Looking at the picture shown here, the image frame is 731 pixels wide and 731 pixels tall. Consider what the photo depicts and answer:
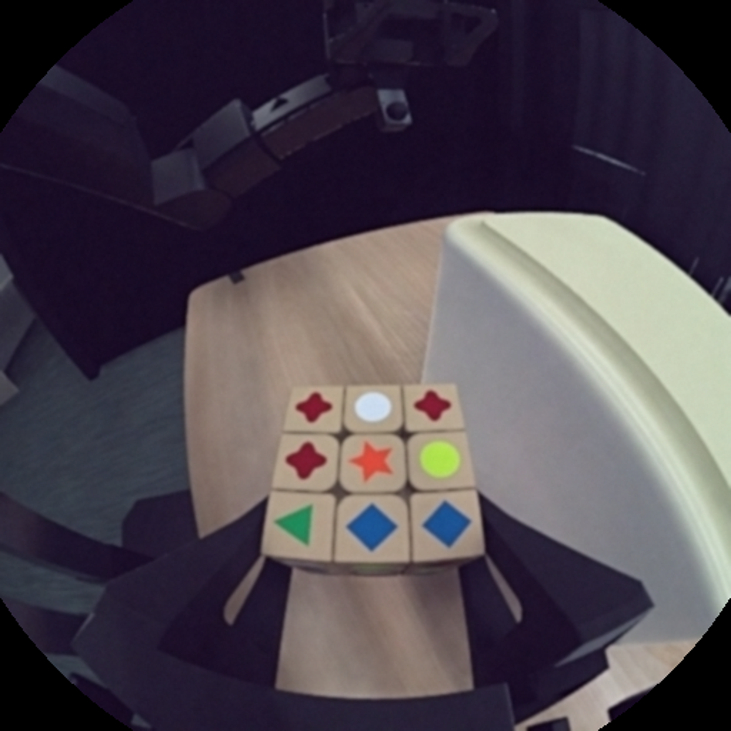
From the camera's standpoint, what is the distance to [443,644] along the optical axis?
0.120 meters

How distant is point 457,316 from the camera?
0.150m

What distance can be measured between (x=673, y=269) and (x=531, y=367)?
0.470 ft

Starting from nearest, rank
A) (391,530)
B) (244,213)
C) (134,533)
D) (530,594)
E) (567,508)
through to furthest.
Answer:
1. (530,594)
2. (391,530)
3. (567,508)
4. (134,533)
5. (244,213)

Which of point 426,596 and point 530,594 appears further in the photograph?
point 426,596

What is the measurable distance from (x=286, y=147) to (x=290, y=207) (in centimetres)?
110.4

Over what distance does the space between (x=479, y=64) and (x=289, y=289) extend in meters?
1.574

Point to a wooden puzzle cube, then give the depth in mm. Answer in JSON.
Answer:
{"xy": [387, 483], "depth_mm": 75}

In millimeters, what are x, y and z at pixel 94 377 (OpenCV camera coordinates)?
(-1577, 71, 1232)

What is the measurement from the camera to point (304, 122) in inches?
9.95

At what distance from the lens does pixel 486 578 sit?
0.236 feet

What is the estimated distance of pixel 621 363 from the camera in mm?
73

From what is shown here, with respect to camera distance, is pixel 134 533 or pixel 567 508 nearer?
pixel 567 508

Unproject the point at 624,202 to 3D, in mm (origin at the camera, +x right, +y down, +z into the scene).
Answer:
(1241, -783, 887)

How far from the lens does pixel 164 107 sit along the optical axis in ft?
2.157

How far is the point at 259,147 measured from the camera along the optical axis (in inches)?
10.25

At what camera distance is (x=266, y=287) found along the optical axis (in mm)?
379

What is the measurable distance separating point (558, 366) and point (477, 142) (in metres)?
1.671
